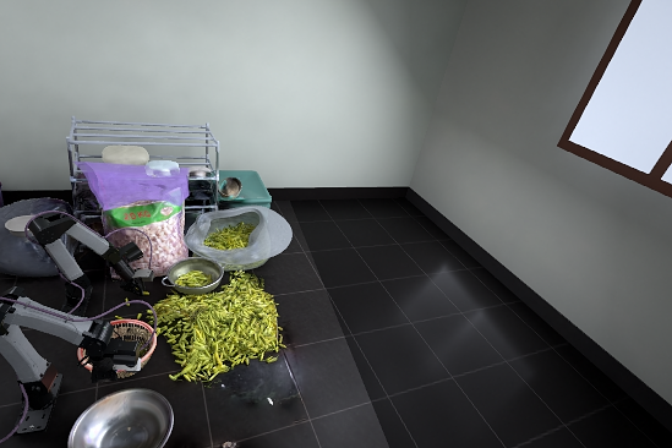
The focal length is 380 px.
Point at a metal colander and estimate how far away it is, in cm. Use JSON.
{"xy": [205, 265], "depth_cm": 187.4}
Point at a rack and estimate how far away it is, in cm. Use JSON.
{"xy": [151, 143], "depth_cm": 172.8}
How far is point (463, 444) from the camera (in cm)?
138.0
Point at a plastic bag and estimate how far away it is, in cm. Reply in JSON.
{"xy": [279, 236], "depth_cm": 193.9}
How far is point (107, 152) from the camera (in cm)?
179.0
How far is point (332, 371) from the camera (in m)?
1.542
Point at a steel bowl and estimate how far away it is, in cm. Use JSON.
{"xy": [107, 425], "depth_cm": 119.1}
